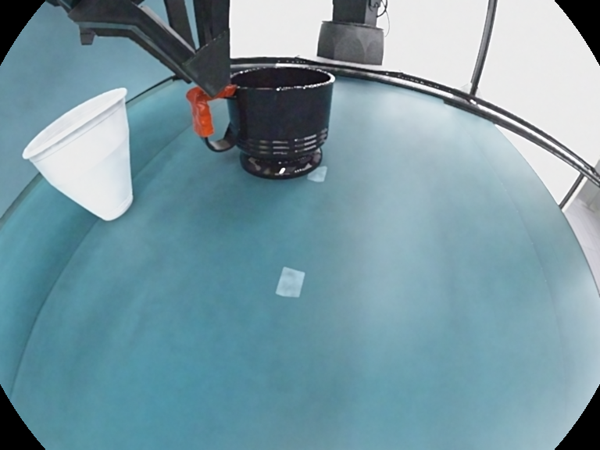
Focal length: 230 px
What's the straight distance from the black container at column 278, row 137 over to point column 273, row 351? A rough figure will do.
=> 11 centimetres
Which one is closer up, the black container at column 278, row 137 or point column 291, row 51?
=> the black container at column 278, row 137
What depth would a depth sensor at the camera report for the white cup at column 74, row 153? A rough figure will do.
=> 8 centimetres
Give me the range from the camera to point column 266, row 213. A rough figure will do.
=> 14 centimetres
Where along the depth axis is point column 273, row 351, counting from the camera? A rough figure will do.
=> 9 centimetres
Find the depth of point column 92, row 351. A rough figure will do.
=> 7 centimetres
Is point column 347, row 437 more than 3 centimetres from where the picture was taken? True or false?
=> true
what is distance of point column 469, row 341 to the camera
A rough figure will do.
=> 9 centimetres
